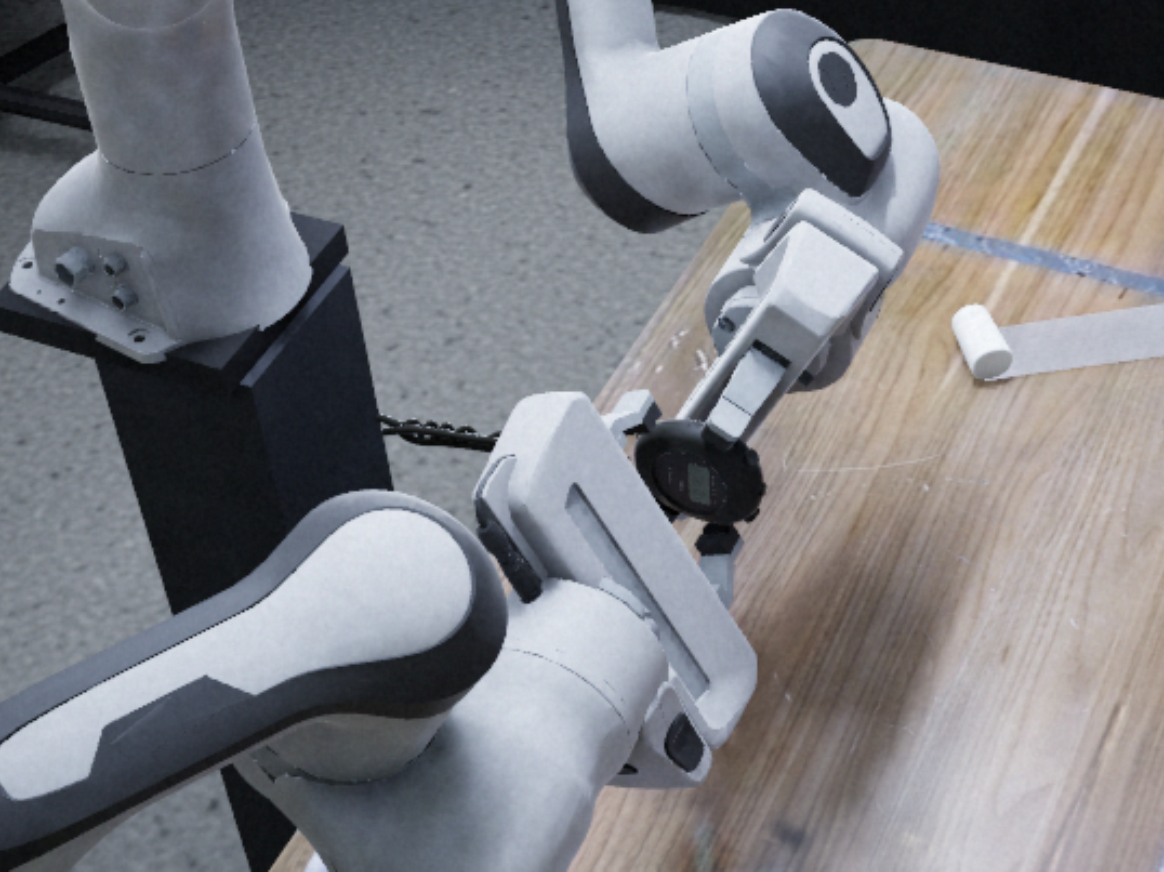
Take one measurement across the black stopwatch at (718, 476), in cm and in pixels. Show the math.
Physical span ≈ 7.2 cm
Edges: (634, 448), (765, 492)
Span in pixels = √((765 − 634)² + (492 − 448)²) = 138 px
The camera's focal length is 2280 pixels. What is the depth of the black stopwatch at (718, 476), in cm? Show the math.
Distance from the camera = focal length × physical span ÷ span in pixels = 2280 × 7.2 ÷ 138 = 119.0 cm
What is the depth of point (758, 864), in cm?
127.8
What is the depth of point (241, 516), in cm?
172.2
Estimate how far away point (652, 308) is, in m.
2.967
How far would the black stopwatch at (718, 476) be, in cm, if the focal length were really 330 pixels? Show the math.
Distance from the camera = focal length × physical span ÷ span in pixels = 330 × 7.2 ÷ 138 = 17.2 cm
